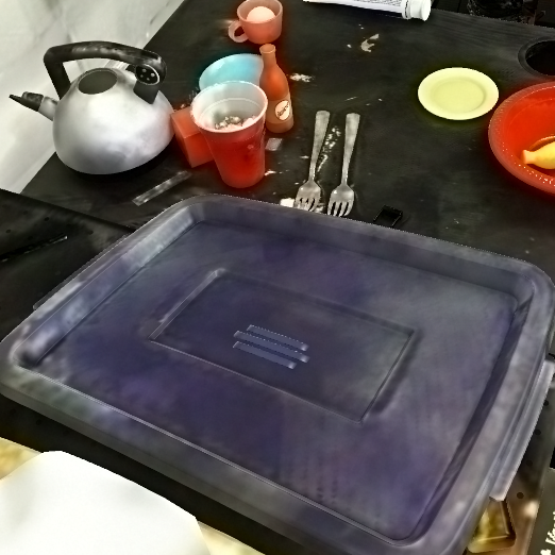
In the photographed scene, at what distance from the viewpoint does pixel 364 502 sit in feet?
1.524

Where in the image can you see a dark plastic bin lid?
(281, 363)

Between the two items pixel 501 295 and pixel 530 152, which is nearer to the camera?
pixel 501 295

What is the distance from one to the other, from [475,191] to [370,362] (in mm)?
334

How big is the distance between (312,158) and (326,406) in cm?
39.4

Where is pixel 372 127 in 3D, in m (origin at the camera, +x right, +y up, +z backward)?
(0.112, 0.177, -0.880)

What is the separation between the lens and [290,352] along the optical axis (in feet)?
1.821

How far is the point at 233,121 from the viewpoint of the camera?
811 mm

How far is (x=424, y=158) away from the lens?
0.838 metres

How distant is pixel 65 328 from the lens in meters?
0.602

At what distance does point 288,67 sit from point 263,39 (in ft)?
0.186

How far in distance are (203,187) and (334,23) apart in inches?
13.02

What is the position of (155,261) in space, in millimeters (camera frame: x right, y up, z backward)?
(-103, 15, -663)

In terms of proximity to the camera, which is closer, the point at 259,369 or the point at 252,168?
the point at 259,369

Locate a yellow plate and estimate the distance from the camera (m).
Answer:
(478,90), 0.894 m

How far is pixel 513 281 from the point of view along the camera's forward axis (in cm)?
55.9

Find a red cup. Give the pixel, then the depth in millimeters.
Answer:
(248,174), 824 millimeters

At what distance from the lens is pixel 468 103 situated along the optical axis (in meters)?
0.882

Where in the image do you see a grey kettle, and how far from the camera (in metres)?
[130,113], 0.830 metres

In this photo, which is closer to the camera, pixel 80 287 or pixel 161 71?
pixel 80 287

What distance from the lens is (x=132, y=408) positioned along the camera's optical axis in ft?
1.754
